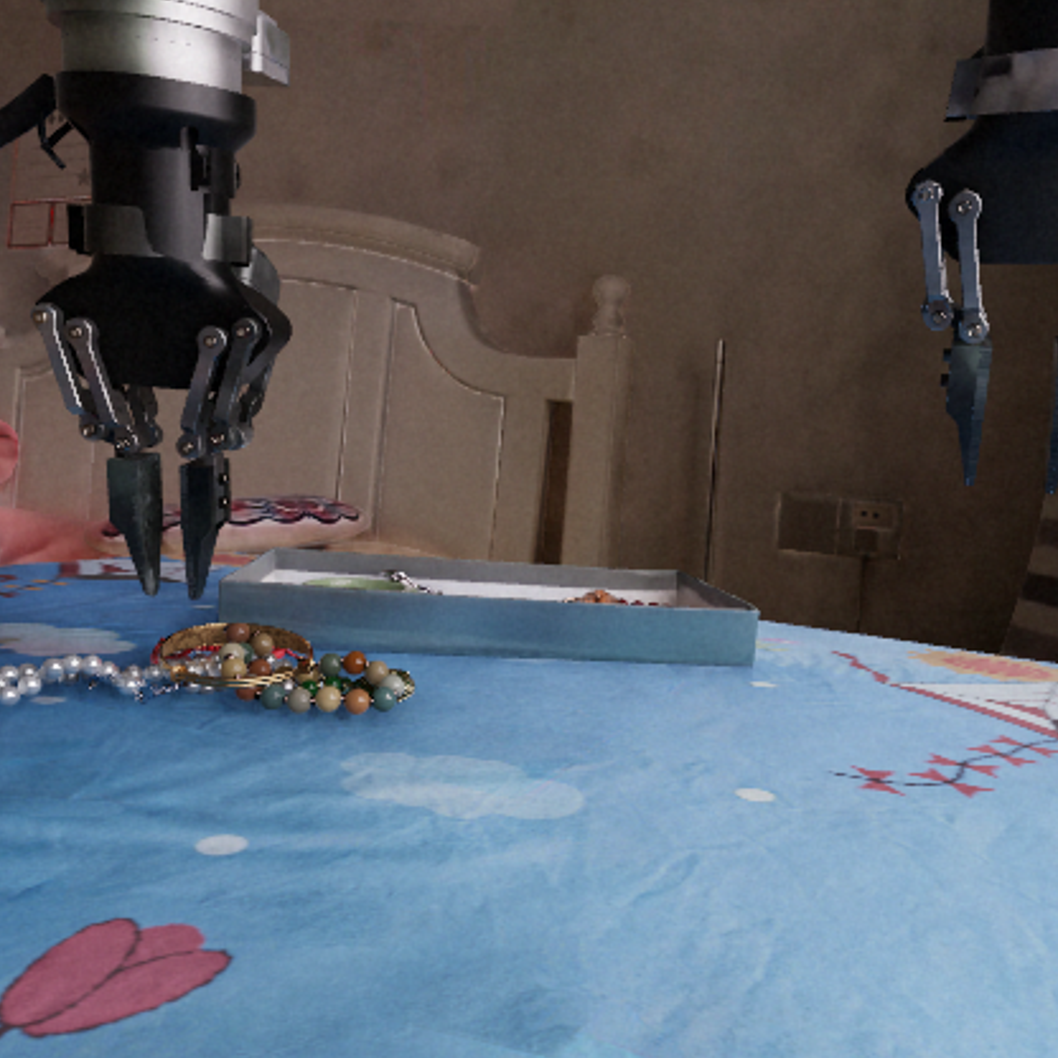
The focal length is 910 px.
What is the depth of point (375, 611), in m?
0.49
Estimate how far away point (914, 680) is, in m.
0.53
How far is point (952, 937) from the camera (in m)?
0.23
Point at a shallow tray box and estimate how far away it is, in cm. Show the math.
Position in the image: (527, 629)
Edges: (218, 594), (757, 625)
Apparent size = sqrt((757 - 218)**2 + (625 - 594)**2) = 540 px
Physical size ~ 29.7 cm
Distance from the camera = focal length * physical size / apparent size = 910 * 29.7 / 540 = 50.0 cm
